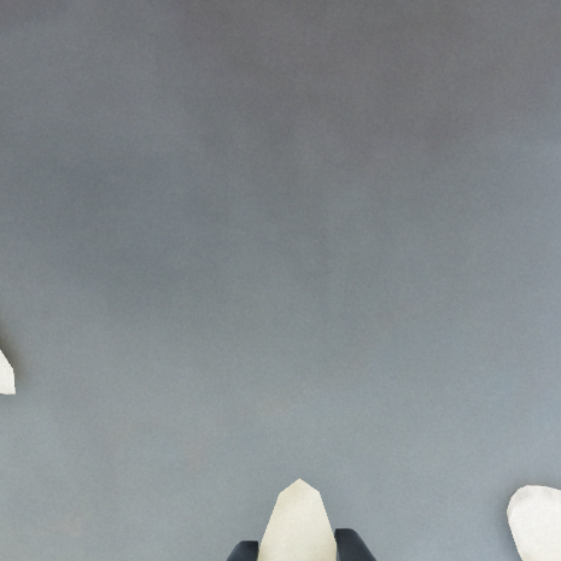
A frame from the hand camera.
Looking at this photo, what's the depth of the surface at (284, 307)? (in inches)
6.1 inches
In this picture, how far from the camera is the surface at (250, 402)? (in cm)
16.4 centimeters
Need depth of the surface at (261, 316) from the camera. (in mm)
156 millimeters
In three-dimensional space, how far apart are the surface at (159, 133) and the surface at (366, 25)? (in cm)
4.6 centimeters
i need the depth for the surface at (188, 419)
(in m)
0.166 meters
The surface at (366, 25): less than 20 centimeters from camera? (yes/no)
Yes
